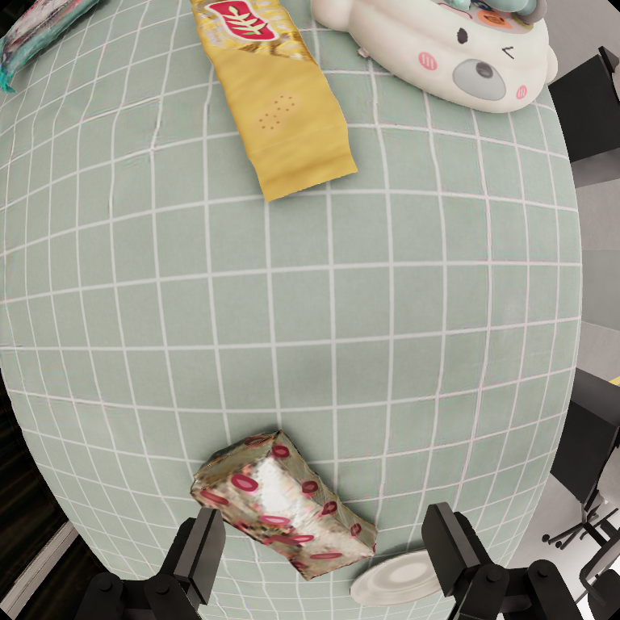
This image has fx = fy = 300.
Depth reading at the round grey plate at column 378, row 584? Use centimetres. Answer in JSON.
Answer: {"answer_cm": 23.4}
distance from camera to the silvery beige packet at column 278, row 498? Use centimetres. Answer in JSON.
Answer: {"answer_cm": 17.4}
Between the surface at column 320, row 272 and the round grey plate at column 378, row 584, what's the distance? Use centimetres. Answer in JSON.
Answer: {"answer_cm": 35.6}
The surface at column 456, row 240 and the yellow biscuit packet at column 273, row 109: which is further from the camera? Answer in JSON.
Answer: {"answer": "surface at column 456, row 240"}
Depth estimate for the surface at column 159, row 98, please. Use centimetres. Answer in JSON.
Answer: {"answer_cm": 16.1}
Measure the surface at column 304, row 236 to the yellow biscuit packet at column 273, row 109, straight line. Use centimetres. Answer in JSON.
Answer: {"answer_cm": 7.9}
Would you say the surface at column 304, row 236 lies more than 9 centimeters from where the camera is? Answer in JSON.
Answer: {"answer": true}
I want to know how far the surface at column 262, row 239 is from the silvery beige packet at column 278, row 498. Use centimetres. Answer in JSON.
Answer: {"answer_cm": 17.3}
